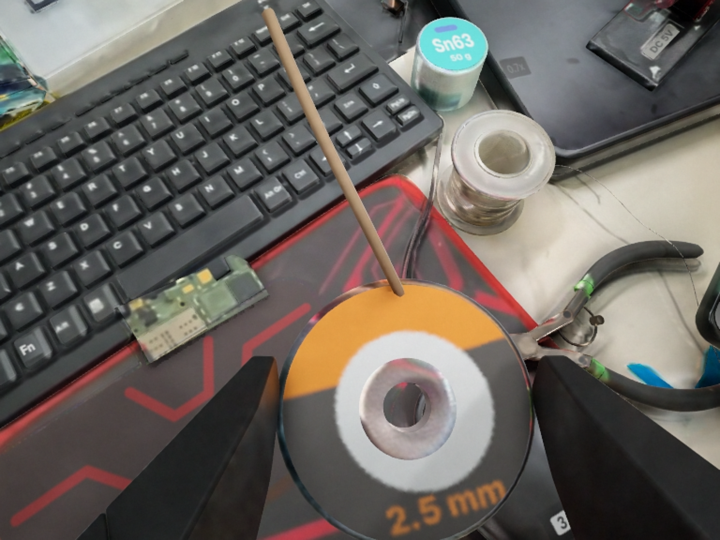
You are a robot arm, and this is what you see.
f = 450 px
Which is at less depth: the desoldering wick roll at (364,474) or the solder wire spool at (501,152)? Answer: The desoldering wick roll
What's the 3D distance the solder wire spool at (501,152) to pixel (471,65)? I need it in cm. A rough figure will do. Answer: 5 cm
If I'm looking through this camera, how far away is the small green circuit board at (208,307)? I need it in cm. A rough figure will do. Answer: 22 cm
Looking at this photo, what's the depth of the small cylindrical container at (457,48)? I need it in cm. A rough figure will do. Answer: 24 cm
Estimate how far pixel (434,472) lies from the small green circuit board at (208,307) in the physical scene. I need it in cm. A rough figure will do. Answer: 17 cm
